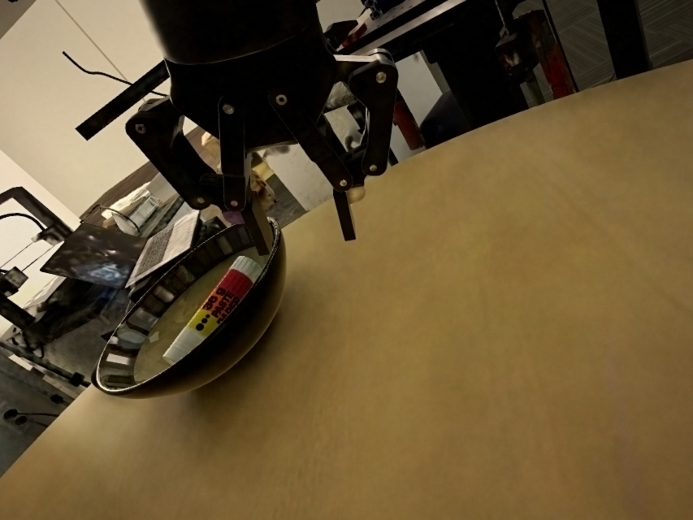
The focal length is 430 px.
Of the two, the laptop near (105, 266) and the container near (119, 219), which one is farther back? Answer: I'd go with the container.
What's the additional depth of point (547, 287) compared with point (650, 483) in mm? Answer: It's 87 mm farther away.
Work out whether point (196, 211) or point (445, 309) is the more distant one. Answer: That's point (196, 211).
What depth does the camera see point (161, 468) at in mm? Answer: Depth: 321 mm.
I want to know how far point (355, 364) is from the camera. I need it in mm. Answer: About 285 mm from the camera.
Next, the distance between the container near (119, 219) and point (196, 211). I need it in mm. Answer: The distance is about 490 mm.
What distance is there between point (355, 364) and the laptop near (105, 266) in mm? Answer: I'd say 1352 mm.
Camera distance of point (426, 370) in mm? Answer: 248 mm.
